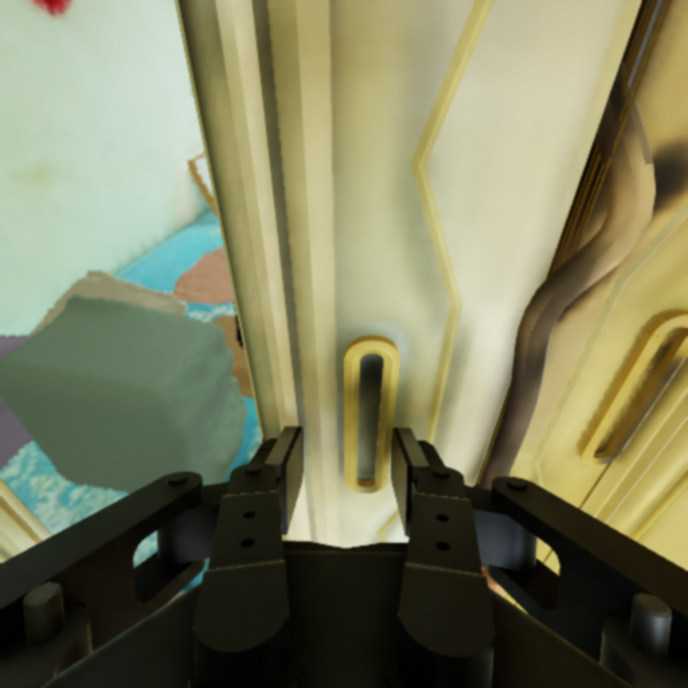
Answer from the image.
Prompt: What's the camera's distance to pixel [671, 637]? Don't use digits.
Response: Six centimetres.

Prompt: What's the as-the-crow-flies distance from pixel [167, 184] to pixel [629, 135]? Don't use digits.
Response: Eleven centimetres.

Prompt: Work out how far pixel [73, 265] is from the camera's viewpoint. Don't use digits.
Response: Ten centimetres.

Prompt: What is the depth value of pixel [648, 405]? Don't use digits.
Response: Sixteen centimetres.

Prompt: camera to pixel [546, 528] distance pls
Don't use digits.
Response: Eight centimetres.

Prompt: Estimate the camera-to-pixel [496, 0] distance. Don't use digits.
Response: Eight centimetres.

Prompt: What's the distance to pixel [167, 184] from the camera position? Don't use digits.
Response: Nine centimetres.

